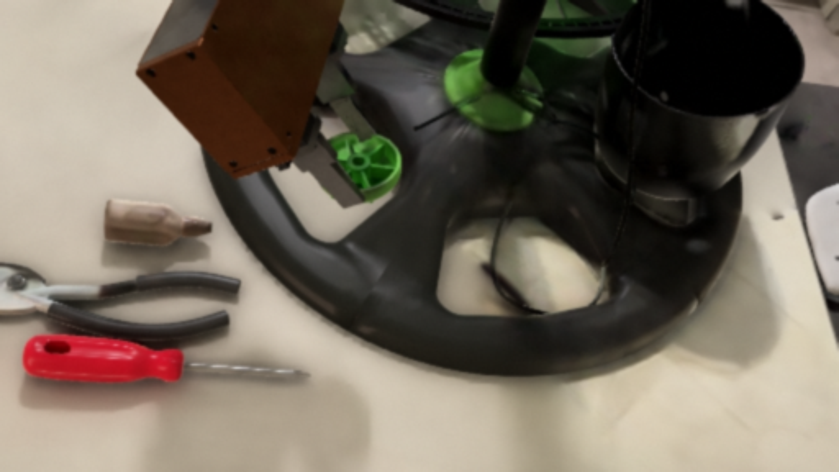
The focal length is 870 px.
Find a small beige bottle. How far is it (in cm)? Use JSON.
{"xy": [167, 223], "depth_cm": 66.3}
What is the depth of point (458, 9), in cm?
82.6
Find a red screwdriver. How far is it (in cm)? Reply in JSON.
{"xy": [72, 354], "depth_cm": 59.3}
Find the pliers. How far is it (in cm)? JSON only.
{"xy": [20, 282], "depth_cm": 63.1}
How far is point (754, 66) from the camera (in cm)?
77.1
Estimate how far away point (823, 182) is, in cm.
128.7
